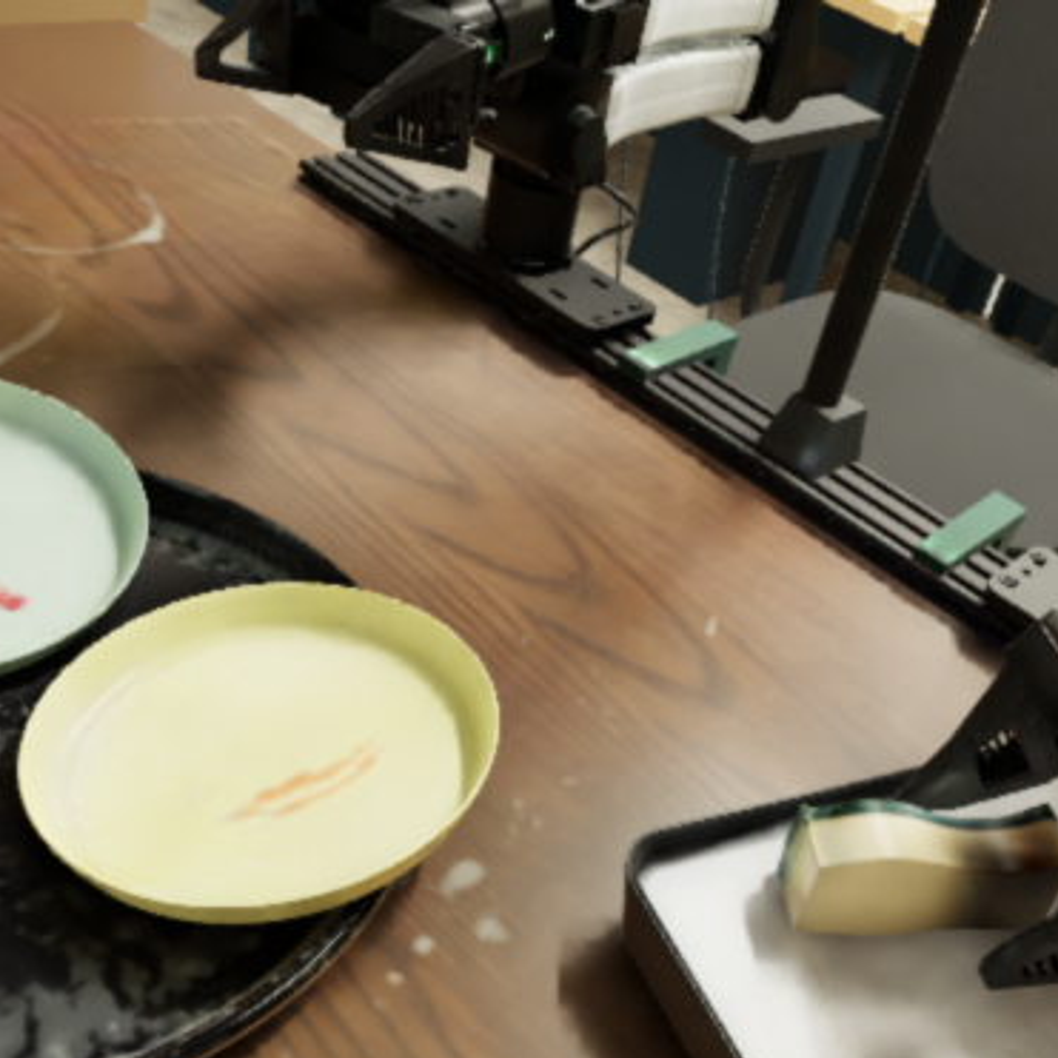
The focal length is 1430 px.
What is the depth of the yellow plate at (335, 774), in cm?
54.8
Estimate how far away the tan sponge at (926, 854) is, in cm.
59.7
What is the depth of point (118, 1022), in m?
0.492
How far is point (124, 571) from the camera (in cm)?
65.2
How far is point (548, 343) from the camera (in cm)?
94.9
